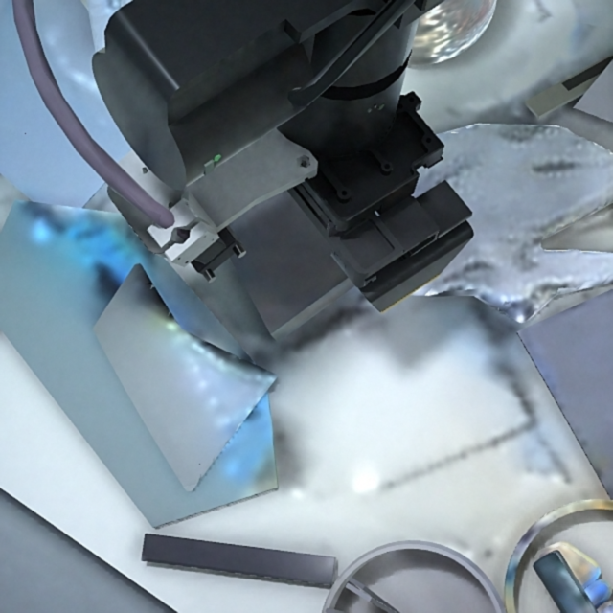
the dark grey bar at (231, 560) depth = 26.7 in
the surface at (238, 191) camera depth = 22.0 in
larger camera distance the teal-grey angular panel at (54, 331) or the surface at (217, 264) = The teal-grey angular panel at (54, 331)
distance camera to the tape roll at (520, 544) = 25.7 in
